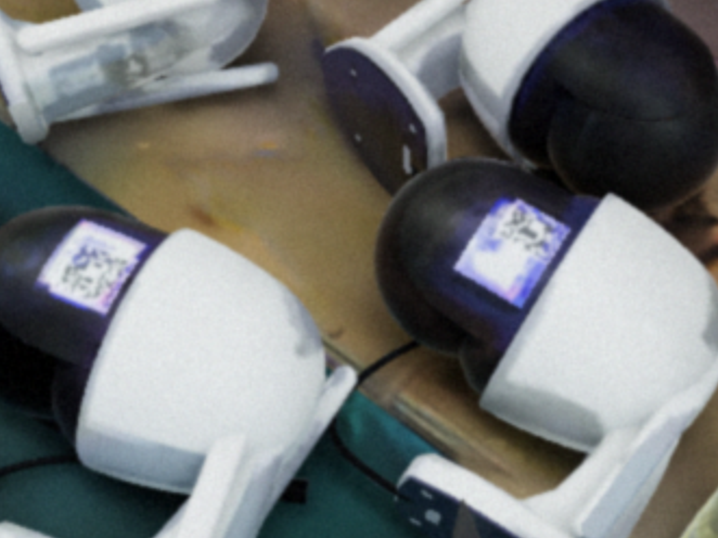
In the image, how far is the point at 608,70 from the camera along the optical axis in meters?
0.494

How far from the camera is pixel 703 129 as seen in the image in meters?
0.494

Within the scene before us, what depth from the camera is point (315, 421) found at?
1.492 ft

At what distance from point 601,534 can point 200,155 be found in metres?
0.306

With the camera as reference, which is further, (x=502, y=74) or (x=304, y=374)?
(x=502, y=74)

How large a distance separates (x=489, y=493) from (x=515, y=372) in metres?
0.058

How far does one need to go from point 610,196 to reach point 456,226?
7.0cm

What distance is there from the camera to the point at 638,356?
1.356ft

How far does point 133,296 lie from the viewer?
401 millimetres

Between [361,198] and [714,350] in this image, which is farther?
[361,198]

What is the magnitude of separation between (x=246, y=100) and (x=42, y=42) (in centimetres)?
12.7

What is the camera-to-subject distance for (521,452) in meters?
0.486

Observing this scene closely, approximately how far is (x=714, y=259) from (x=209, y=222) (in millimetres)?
267

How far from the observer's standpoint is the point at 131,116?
597 mm

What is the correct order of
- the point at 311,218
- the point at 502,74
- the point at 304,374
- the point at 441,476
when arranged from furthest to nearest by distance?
the point at 311,218, the point at 502,74, the point at 304,374, the point at 441,476

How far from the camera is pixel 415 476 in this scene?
0.397 m

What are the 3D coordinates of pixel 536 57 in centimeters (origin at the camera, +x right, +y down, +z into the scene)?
(8.6, -10.2, 51.6)

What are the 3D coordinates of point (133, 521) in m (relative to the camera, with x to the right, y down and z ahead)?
(-0.100, 0.112, 0.461)

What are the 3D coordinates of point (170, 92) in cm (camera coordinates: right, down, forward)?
(-10.4, -9.7, 58.1)

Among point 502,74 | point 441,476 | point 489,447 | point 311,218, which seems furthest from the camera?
point 311,218

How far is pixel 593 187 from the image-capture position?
516 millimetres

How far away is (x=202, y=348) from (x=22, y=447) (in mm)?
135
